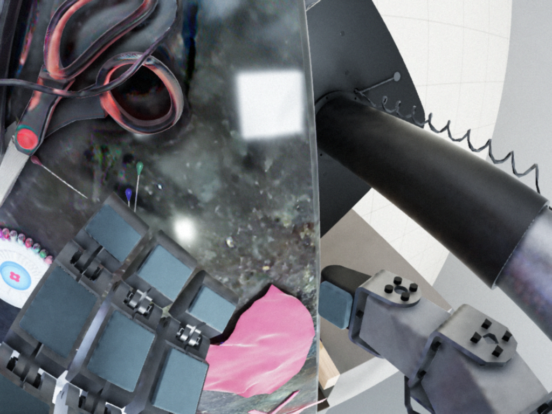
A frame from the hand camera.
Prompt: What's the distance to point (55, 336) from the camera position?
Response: about 6.9 centimetres

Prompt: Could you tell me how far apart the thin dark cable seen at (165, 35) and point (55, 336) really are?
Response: about 13.5 centimetres

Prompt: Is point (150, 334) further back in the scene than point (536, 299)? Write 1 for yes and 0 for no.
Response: 0

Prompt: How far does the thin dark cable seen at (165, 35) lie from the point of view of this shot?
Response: about 10.3 centimetres

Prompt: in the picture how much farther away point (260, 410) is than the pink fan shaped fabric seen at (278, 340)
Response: about 15.9 centimetres

